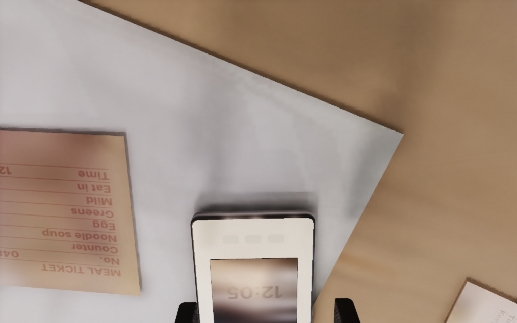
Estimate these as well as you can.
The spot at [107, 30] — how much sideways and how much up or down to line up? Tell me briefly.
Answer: 7.0 cm left and 12.6 cm up in the gripper frame.
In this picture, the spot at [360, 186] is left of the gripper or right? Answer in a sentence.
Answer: It's right for the spot at [360, 186].
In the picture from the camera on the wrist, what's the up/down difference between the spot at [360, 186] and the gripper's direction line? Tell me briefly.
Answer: Just 5.1 cm up.
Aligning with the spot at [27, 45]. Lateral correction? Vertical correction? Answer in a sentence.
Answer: Correction is 10.6 cm left and 12.0 cm up.
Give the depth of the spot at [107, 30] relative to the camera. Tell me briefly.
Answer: 16.8 cm, roughly.
